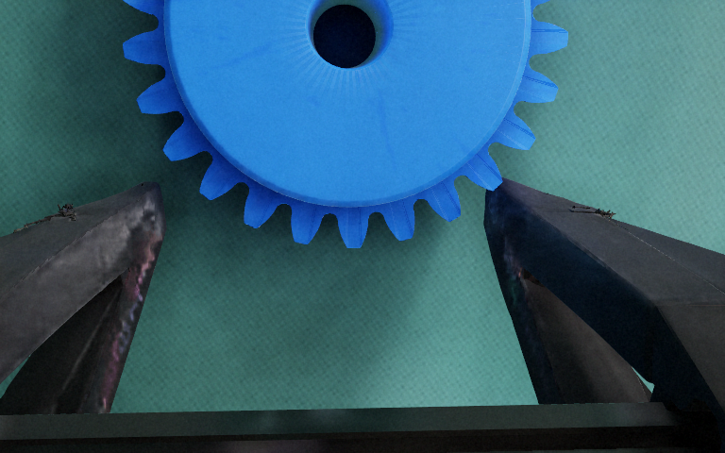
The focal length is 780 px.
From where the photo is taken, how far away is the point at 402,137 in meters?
0.13

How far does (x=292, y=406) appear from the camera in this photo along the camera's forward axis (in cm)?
18.7

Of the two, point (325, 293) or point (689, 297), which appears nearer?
point (689, 297)

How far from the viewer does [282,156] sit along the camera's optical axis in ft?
0.43

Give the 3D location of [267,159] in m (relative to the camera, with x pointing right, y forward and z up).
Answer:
(-0.016, 0.130, 0.011)

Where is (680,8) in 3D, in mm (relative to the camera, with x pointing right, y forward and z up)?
(70, 172, 48)

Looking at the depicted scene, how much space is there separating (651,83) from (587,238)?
7.4 cm

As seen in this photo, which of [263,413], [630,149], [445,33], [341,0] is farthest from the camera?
[630,149]

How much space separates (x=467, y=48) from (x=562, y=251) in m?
0.04

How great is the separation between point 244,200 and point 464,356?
64 millimetres

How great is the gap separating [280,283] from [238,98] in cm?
6.4

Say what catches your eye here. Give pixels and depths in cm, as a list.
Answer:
- blue gear (249,118): 12.8 cm

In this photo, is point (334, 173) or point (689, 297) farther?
point (334, 173)

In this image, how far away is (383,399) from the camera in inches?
7.40

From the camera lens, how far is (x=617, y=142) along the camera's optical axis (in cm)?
17.8

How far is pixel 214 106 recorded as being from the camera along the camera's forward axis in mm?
128

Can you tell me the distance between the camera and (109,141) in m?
0.17

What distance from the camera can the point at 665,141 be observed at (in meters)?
0.18
